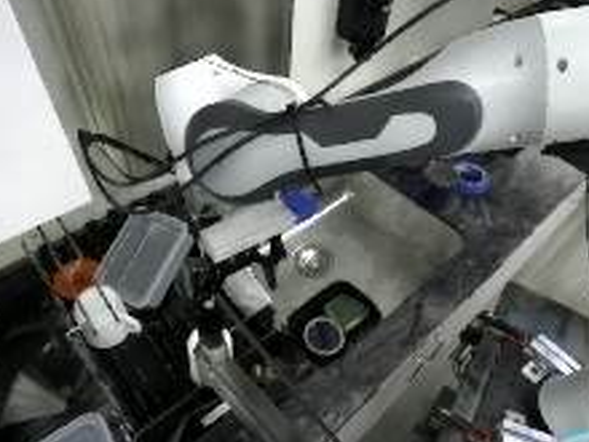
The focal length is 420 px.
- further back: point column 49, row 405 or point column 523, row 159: Point column 523, row 159
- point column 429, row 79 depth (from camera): 334 mm
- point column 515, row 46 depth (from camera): 334 mm
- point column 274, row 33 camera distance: 650 mm
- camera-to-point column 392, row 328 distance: 875 mm
